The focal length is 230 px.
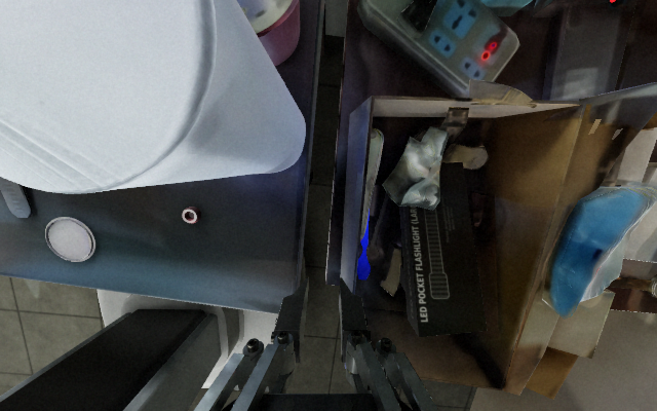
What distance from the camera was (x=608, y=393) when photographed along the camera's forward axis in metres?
0.583

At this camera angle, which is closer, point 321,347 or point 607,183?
point 607,183

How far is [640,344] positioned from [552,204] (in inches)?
26.89

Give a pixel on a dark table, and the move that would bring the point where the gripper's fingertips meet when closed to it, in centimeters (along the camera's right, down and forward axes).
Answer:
(369, 59), offset (5.9, -25.4, 13.3)

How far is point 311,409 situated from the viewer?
7.6 centimetres

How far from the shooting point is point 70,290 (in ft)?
2.881

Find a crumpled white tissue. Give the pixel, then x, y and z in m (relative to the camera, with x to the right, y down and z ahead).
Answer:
(424, 182), at (0.119, -0.029, 0.281)

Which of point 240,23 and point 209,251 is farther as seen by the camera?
point 209,251

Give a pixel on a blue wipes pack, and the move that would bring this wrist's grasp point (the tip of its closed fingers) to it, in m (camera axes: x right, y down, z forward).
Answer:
[589,222], offset (0.269, -0.040, 0.057)

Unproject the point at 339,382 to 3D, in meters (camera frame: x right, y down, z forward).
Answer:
(0.048, 0.781, 0.999)

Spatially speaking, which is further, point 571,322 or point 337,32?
point 337,32

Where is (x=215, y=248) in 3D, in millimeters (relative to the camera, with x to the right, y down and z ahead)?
(-108, 41, 216)

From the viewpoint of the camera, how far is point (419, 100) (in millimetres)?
203

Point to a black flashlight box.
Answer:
(433,290)

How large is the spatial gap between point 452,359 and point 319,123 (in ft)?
2.227

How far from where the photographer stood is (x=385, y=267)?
36.4 cm

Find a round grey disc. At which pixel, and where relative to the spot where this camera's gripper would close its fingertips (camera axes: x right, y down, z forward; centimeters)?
[71,237], offset (-23.5, -2.7, 3.8)

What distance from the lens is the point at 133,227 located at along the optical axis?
210 mm

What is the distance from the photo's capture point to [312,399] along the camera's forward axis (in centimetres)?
7.9

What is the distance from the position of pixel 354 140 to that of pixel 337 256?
0.189m

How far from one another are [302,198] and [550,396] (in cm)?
47.4

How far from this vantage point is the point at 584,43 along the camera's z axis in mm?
284
